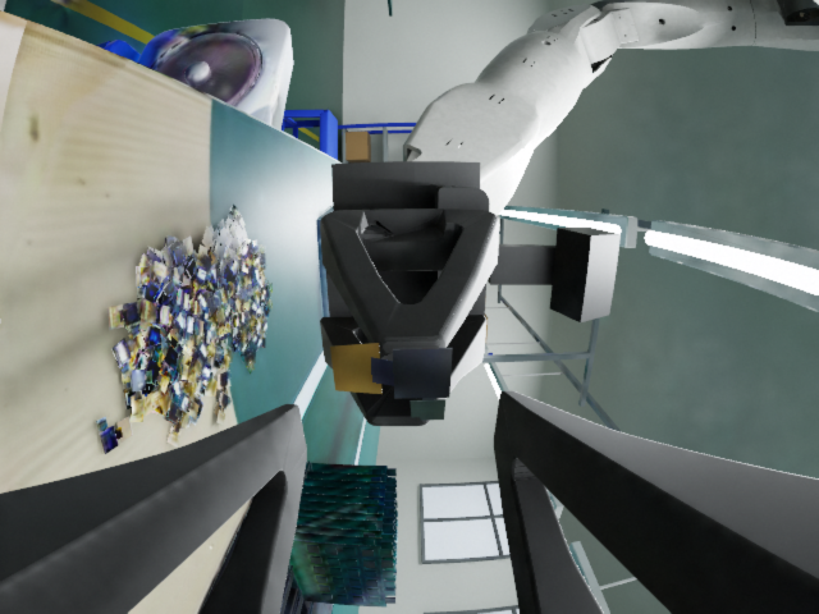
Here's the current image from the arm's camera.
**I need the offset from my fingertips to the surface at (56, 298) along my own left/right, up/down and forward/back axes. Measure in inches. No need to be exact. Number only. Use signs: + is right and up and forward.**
(-6, 1, 2)

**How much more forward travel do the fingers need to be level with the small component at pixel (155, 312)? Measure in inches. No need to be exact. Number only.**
5

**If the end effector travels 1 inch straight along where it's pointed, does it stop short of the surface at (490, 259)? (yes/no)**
Yes.

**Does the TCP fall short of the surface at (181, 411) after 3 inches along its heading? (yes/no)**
Yes.

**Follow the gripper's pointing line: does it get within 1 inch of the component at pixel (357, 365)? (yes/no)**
Yes.

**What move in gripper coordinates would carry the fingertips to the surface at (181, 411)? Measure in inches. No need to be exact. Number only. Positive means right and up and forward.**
(-6, -4, 5)

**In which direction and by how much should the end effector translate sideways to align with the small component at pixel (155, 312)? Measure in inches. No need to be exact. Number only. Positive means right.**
-6

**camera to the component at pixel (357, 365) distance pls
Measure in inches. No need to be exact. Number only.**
3

